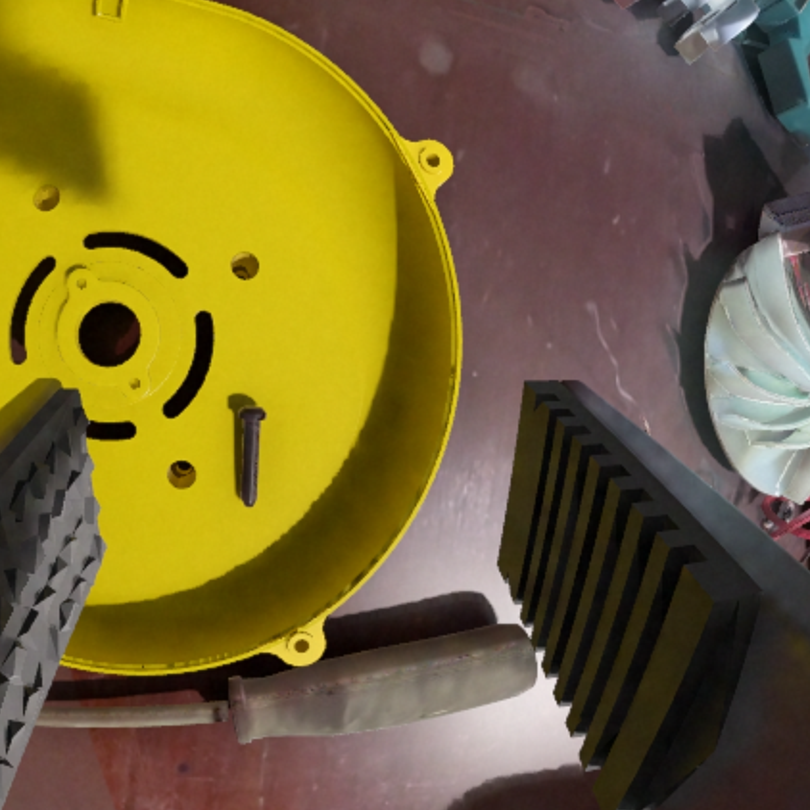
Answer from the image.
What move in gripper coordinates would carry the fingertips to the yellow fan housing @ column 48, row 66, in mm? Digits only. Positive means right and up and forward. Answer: -67, +61, +106
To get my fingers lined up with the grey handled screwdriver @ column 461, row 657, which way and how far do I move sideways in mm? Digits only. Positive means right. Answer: +44
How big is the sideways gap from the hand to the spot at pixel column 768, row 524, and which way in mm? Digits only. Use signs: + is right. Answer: +185
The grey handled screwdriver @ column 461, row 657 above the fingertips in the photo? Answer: no
